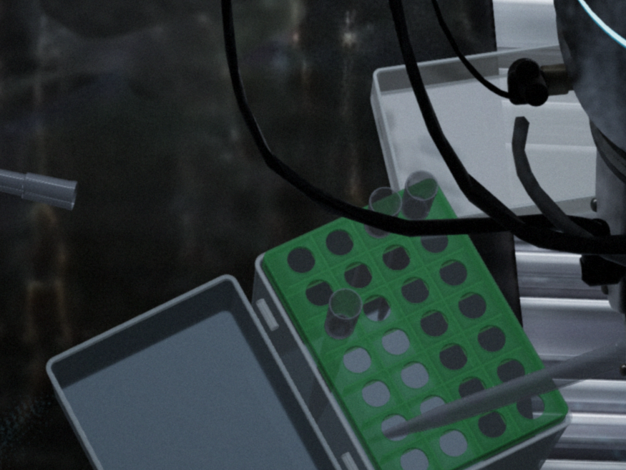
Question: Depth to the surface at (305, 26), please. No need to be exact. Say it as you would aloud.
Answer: One hundred forty-three centimetres

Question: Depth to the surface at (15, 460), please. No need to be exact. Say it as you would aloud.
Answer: One hundred thirty-three centimetres

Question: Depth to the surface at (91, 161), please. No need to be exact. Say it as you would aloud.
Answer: One hundred thirty-nine centimetres

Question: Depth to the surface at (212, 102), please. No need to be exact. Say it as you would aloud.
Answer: One hundred forty-one centimetres

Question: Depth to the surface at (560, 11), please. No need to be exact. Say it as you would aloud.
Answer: Eighty-five centimetres

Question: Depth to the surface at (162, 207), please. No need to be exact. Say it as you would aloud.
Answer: One hundred thirty-nine centimetres

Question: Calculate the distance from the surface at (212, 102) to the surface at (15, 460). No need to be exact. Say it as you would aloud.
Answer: Twenty centimetres

